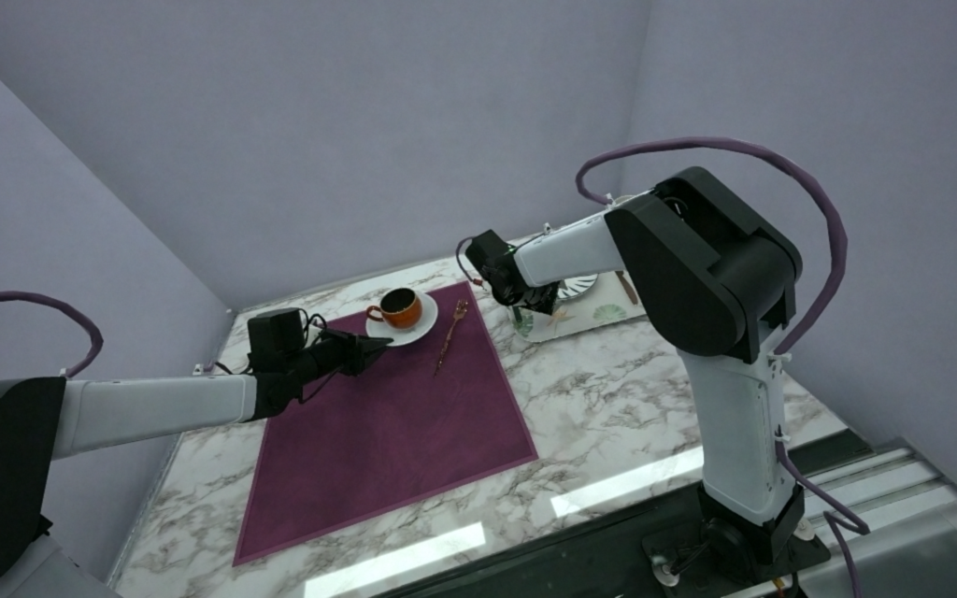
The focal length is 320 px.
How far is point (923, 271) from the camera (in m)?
0.391
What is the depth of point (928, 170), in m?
0.366
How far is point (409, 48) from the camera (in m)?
0.636
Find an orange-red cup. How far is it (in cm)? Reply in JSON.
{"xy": [407, 306], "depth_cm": 69.1}
